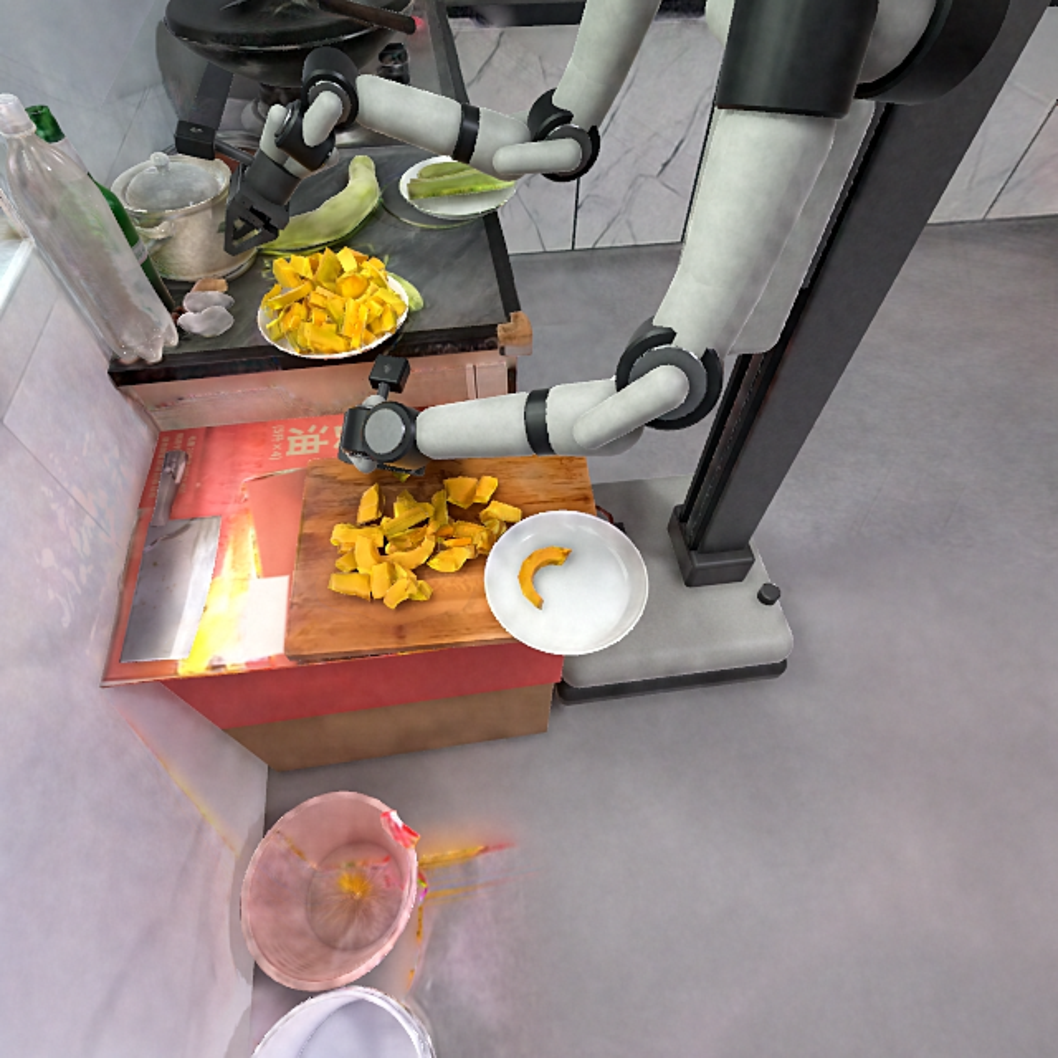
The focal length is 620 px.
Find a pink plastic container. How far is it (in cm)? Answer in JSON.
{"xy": [323, 905], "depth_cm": 111.4}
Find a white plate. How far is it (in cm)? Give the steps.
Position in the image: (579, 602)
Opposite edges: (484, 582), (647, 582)
Size in the image = 647 − 484 = 163 px
Real size ≈ 20.1 cm
Depth = focal length × real size / size in the image = 620 × 20.1 / 163 = 76.5 cm
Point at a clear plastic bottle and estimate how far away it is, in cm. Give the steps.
Position in the image: (119, 308)
Opposite edges: (57, 266), (118, 224)
Size in the image = √((118 − 57)² + (266 − 224)²) = 74 px
Real size ≈ 8.3 cm
Depth = focal length × real size / size in the image = 620 × 8.3 / 74 = 69.5 cm
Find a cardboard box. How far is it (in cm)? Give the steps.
Position in the image: (384, 734)
Opposite edges: (249, 750), (550, 707)
Size in the image = √((550 − 249)² + (750 − 707)²) = 304 px
Real size ≈ 54.5 cm
Depth = focal length × real size / size in the image = 620 × 54.5 / 304 = 111.2 cm
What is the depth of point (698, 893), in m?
1.137
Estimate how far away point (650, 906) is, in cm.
112.4
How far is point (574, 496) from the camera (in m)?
0.866
